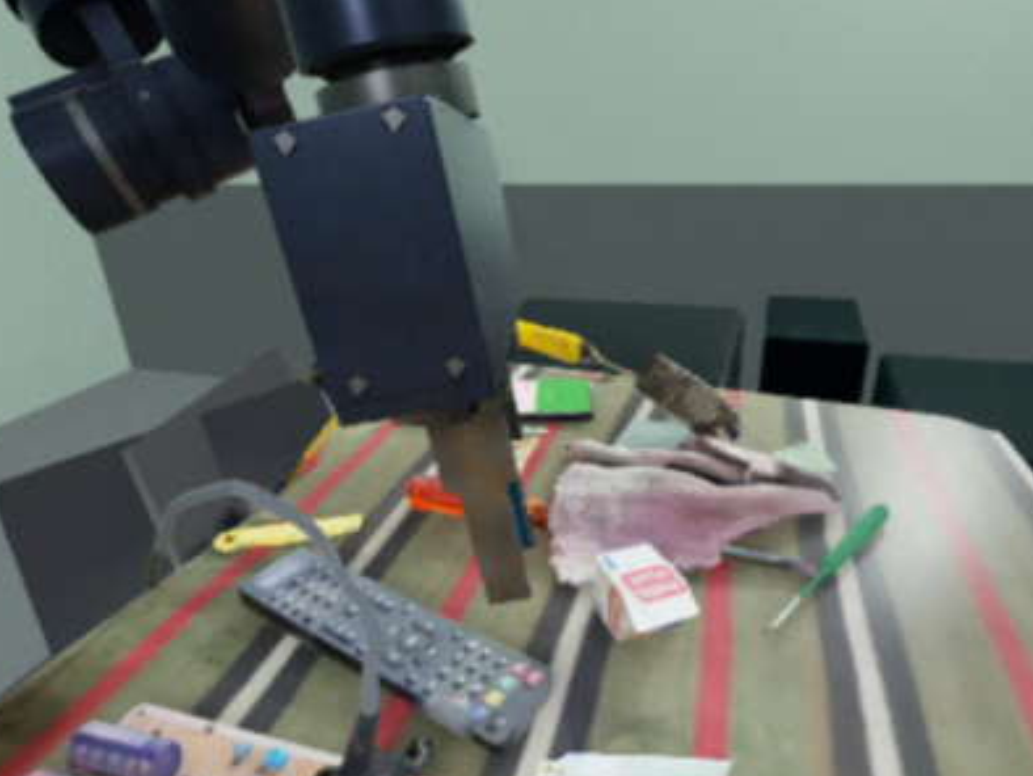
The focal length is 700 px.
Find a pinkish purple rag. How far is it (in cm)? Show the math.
Position in the image: (682, 475)
Edge pixels: (548, 514), (838, 501)
Size in the image = √((838 − 548)² + (514 − 501)²) = 290 px
True size ≈ 18.6 cm
Distance = focal length × true size ÷ size in the image = 700 × 18.6 ÷ 290 = 44.9 cm
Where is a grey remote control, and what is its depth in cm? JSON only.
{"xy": [507, 682], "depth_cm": 30.9}
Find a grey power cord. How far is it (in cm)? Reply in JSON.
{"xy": [263, 499], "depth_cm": 27.2}
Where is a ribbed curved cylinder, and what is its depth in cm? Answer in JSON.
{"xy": [677, 384], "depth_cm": 48.5}
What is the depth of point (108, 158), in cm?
38.2
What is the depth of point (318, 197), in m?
0.162
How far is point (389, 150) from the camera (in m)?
0.159
